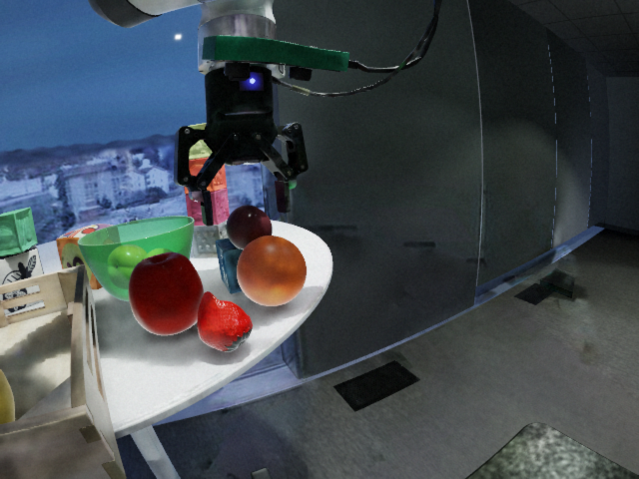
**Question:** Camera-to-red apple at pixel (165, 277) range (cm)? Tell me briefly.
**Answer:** Estimated at 26.0 cm.

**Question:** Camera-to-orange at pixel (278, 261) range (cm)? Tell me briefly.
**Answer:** Estimated at 30.3 cm.

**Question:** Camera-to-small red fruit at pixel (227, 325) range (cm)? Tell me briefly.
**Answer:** Estimated at 23.3 cm.

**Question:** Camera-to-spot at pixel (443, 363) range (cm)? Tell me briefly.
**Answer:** Estimated at 177.4 cm.

